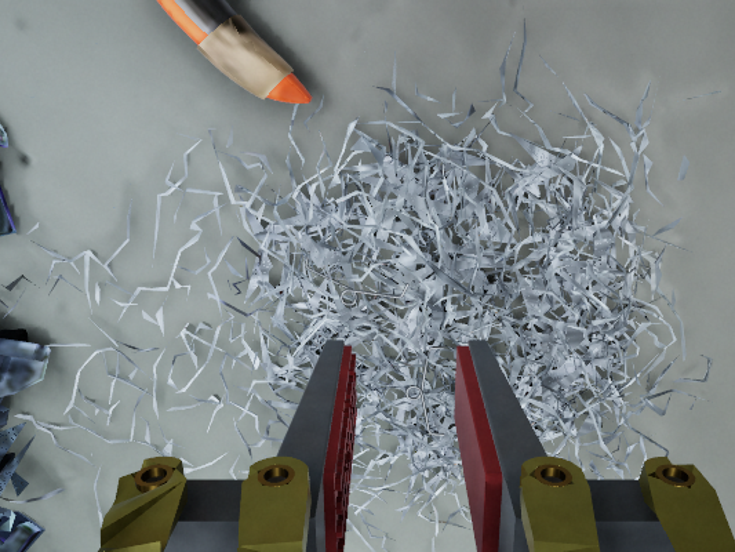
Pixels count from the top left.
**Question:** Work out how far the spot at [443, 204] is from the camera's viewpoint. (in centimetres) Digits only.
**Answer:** 20.0

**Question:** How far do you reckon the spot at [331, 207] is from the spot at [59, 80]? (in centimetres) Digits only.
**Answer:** 8.6

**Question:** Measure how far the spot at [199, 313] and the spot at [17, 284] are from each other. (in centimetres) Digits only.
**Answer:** 5.8

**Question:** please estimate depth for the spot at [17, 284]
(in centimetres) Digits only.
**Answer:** 21.8

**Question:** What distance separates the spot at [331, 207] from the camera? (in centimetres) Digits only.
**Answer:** 20.3

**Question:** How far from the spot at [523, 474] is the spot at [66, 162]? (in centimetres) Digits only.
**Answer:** 16.5

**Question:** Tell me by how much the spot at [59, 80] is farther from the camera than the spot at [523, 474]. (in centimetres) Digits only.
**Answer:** 8.8

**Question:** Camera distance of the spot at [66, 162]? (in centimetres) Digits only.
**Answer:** 20.5

